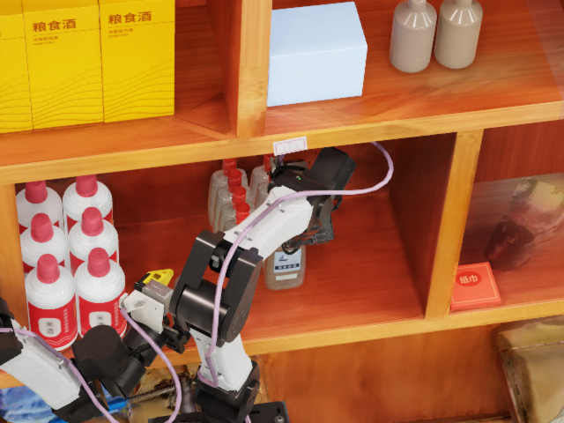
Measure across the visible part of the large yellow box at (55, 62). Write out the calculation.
Real size ≈ 9.7 cm
Edge pixels: (27, 64), (101, 59)
Size in the image = √((101 − 27)² + (64 − 59)²) = 74 px
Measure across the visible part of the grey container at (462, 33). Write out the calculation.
Real size ≈ 5.8 cm
Edge pixels: (437, 30), (478, 36)
Size in the image = √((478 − 437)² + (36 − 30)²) = 41 px
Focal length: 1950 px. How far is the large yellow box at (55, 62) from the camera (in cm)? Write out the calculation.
Distance from the camera = focal length × real size ÷ size in the image = 1950 × 9.7 ÷ 74 = 255.6 cm
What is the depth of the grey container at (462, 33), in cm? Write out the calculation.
Distance from the camera = focal length × real size ÷ size in the image = 1950 × 5.8 ÷ 41 = 275.9 cm
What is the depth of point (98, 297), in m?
2.920
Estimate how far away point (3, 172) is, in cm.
261.1
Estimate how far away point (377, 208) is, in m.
3.215
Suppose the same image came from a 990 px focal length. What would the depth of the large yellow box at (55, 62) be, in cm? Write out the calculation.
Distance from the camera = focal length × real size ÷ size in the image = 990 × 9.7 ÷ 74 = 129.8 cm
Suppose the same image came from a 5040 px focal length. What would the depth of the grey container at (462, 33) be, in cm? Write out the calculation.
Distance from the camera = focal length × real size ÷ size in the image = 5040 × 5.8 ÷ 41 = 713.0 cm
